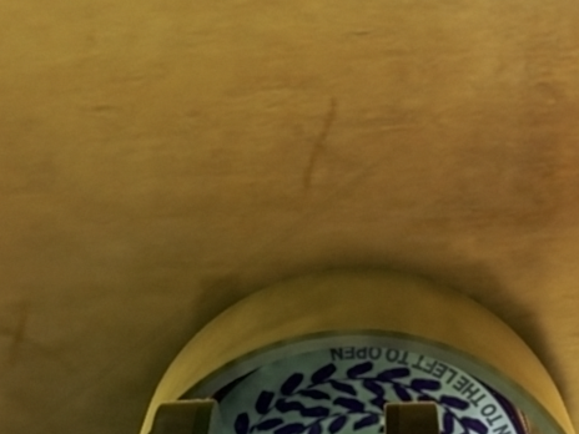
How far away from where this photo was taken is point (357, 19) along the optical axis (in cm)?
15.6

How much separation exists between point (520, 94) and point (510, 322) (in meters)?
0.044

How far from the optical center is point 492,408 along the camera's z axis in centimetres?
17.5

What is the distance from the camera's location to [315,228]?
0.172m

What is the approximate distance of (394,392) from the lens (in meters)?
0.175

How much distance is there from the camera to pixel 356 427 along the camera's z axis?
17.9 centimetres

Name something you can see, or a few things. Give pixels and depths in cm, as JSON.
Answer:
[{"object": "tape roll", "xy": [456, 327], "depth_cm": 16.0}]

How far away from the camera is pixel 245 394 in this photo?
177 millimetres

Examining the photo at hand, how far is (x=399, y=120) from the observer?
0.162 m

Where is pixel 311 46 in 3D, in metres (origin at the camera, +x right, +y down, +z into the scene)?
(0.004, -0.028, 0.158)

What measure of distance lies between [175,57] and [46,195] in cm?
3.4

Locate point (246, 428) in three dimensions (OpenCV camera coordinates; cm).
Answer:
(-0.8, 3.8, 18.0)

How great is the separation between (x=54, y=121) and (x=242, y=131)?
32 mm

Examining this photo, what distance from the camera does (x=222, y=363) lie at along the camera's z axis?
15.8 cm
